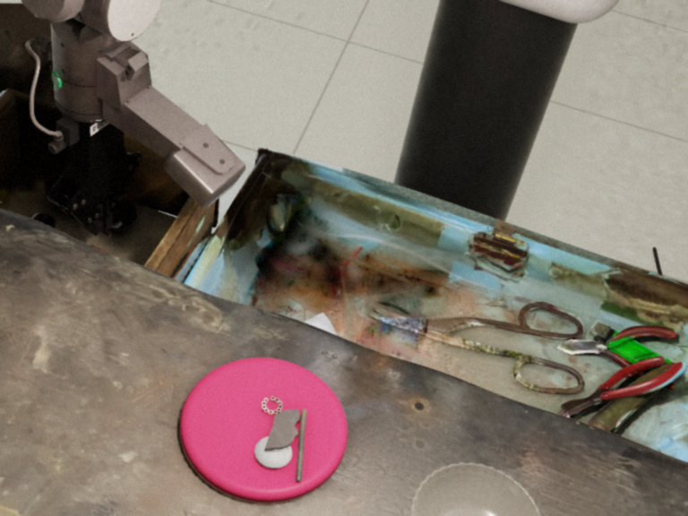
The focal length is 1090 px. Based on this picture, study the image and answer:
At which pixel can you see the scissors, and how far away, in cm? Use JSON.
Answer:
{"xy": [432, 331], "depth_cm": 101.5}

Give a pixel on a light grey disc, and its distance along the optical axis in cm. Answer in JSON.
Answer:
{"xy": [272, 456], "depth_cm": 78.3}

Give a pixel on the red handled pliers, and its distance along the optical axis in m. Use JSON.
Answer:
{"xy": [572, 408], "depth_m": 0.969}

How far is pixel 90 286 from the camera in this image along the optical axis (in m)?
0.878

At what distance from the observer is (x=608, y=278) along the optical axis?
1.032 metres

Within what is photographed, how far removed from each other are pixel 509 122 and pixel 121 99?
1.253 feet

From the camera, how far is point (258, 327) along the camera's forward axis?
87.6cm

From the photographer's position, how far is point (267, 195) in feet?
3.459

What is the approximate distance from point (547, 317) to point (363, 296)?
0.181 metres

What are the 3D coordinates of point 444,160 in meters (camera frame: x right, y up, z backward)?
(0.100, 0.096, -1.081)

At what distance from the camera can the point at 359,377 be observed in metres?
0.857

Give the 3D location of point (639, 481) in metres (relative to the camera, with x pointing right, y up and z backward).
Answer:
(0.225, -0.170, -0.830)

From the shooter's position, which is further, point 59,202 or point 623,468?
point 59,202

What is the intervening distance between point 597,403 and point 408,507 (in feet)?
0.868

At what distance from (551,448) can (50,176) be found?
577mm

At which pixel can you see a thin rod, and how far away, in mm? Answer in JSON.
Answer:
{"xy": [299, 458], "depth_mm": 783}

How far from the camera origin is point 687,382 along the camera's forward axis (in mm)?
1023

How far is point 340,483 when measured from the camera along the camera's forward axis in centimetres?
79.0

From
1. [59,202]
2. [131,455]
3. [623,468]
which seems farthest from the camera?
[59,202]

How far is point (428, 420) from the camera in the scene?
0.839 m

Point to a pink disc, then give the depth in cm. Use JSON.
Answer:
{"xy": [228, 391], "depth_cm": 81.8}

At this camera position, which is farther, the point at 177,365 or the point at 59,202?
the point at 59,202
